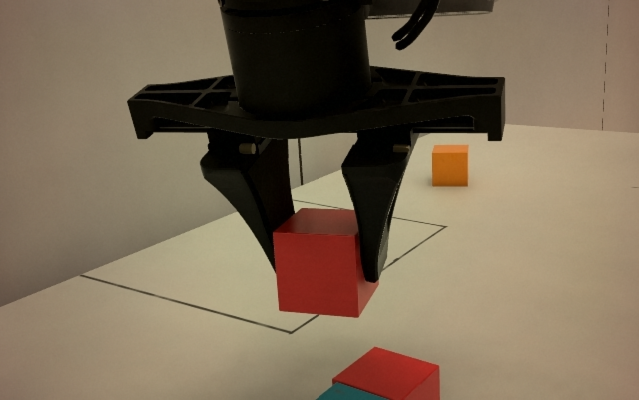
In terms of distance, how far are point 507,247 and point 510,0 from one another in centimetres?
77.4

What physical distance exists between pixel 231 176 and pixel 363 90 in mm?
67

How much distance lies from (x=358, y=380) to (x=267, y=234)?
0.289ft

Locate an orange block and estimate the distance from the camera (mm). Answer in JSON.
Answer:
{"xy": [451, 159], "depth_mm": 803}

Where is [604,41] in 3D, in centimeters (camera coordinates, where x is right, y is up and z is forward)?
(68.4, 38.0, 173.5)

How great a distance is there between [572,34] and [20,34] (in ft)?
4.197

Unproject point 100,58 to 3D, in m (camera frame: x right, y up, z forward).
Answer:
(-0.186, 0.120, 0.612)

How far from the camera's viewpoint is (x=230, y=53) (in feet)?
0.946

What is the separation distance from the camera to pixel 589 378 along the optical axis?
41.8 cm

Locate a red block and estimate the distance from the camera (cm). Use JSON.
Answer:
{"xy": [305, 249], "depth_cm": 32.6}

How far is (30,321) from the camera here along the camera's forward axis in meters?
0.538

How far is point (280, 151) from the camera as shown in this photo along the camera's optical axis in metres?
0.340

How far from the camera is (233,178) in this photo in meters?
0.310

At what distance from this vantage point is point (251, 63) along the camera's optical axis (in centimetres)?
27.8

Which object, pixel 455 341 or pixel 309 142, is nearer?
pixel 455 341

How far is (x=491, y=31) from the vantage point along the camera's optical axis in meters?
1.224

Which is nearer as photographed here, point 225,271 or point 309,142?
point 225,271

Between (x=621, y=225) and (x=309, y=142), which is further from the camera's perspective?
(x=309, y=142)

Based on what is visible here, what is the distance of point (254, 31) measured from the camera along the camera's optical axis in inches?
10.59
